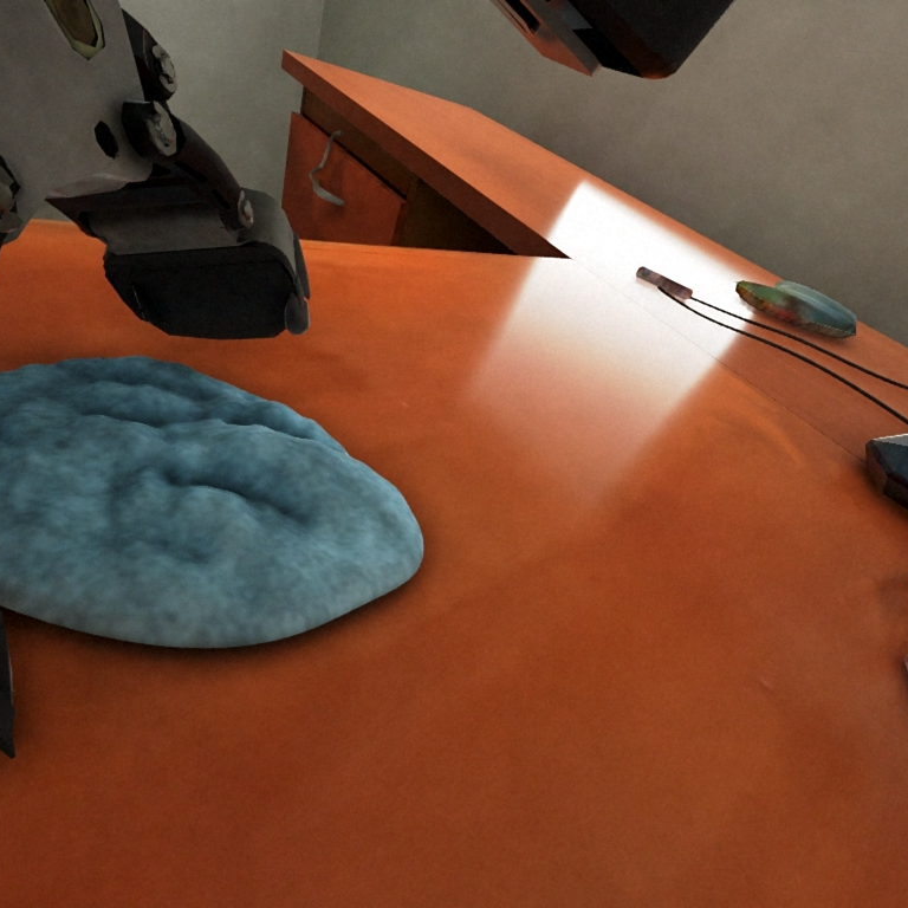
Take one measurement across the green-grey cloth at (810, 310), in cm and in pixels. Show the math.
Actual size ≈ 15.0 cm
Edge pixels: (735, 285), (855, 325)
Apparent size = √((855 - 735)² + (325 - 285)²) = 126 px
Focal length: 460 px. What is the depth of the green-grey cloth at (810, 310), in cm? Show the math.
Distance = focal length · actual size / apparent size = 460 · 15.0 / 126 = 54.8 cm
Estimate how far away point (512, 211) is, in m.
0.525
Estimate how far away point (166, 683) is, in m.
0.103
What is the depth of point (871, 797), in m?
0.136
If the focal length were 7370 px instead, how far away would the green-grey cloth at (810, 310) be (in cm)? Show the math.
Distance = focal length · actual size / apparent size = 7370 · 15.0 / 126 = 877.4 cm
